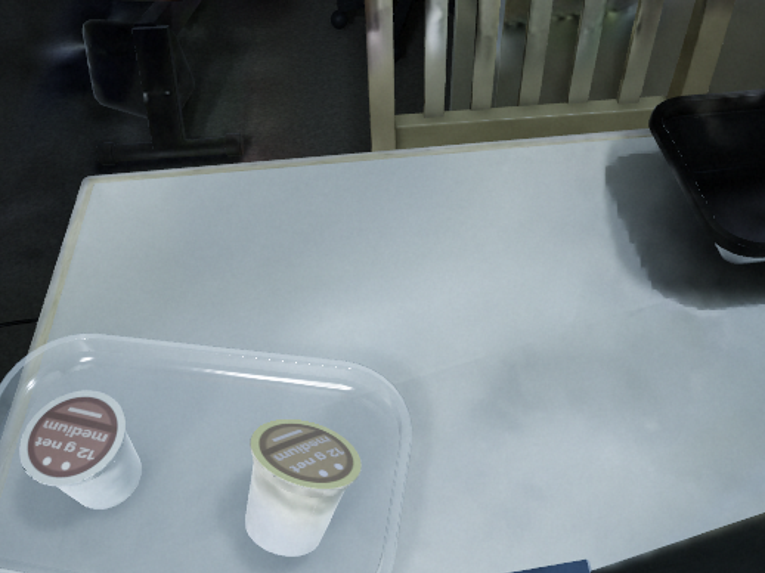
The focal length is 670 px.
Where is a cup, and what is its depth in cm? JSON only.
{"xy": [284, 477], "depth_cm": 27.3}
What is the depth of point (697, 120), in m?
0.418
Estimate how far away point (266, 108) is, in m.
1.813
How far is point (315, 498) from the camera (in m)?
0.279
